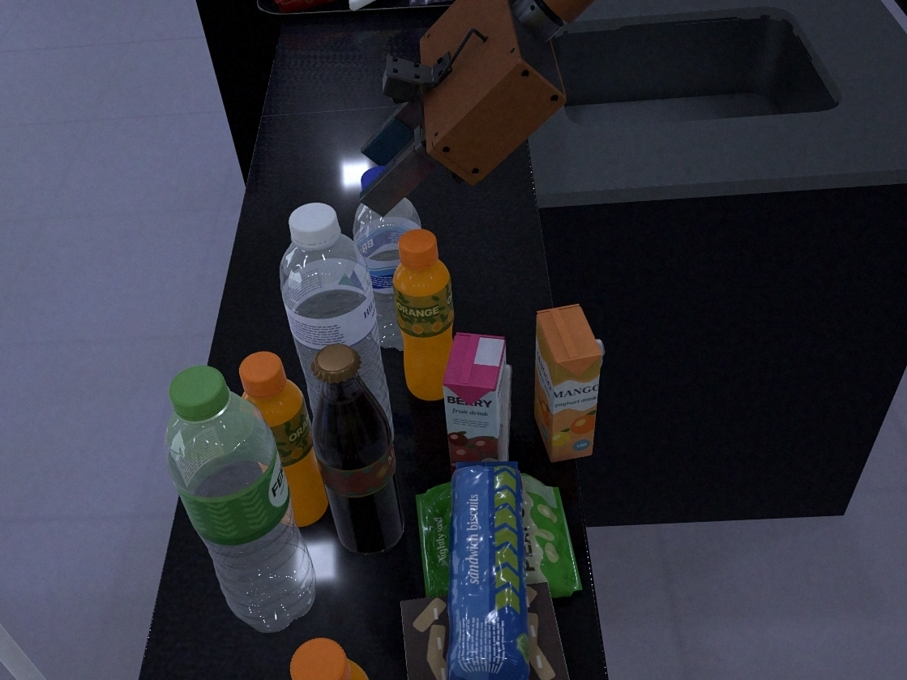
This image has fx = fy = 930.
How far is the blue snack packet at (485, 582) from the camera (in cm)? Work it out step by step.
True span ≈ 4.9 cm
Opposite edges: (449, 583), (525, 581)
Span in the image = √((525 - 449)² + (583 - 581)²) = 76 px
Depth = focal length × true span / span in the image = 930 × 4.9 / 76 = 60.0 cm
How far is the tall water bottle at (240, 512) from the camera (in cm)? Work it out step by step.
True span ≈ 6.0 cm
Opposite edges: (196, 531), (290, 493)
Span in the image = √((290 - 196)² + (531 - 493)²) = 101 px
Depth = focal length × true span / span in the image = 930 × 6.0 / 101 = 55.2 cm
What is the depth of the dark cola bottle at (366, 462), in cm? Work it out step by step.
True span ≈ 5.2 cm
Opposite edges: (320, 474), (394, 455)
Span in the image = √((394 - 320)² + (474 - 455)²) = 76 px
Depth = focal length × true span / span in the image = 930 × 5.2 / 76 = 63.6 cm
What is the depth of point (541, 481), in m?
0.712
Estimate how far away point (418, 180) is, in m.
0.685
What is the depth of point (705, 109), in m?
1.867
